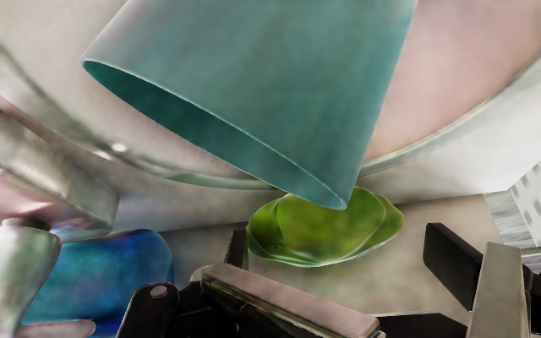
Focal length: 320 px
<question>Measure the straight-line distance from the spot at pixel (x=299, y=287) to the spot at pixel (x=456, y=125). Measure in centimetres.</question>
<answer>The Euclidean distance from the spot at pixel (x=299, y=287) to the spot at pixel (x=456, y=125) measures 11 cm.</answer>
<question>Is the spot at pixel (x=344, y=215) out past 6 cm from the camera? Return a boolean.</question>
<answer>True</answer>
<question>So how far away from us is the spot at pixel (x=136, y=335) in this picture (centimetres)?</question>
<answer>The spot at pixel (x=136, y=335) lies at roughly 8 cm from the camera.</answer>
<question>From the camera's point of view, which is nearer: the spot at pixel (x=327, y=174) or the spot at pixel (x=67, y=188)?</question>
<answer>Comparing how far the spot at pixel (x=327, y=174) and the spot at pixel (x=67, y=188) are from the camera, the nearer is the spot at pixel (x=327, y=174).</answer>
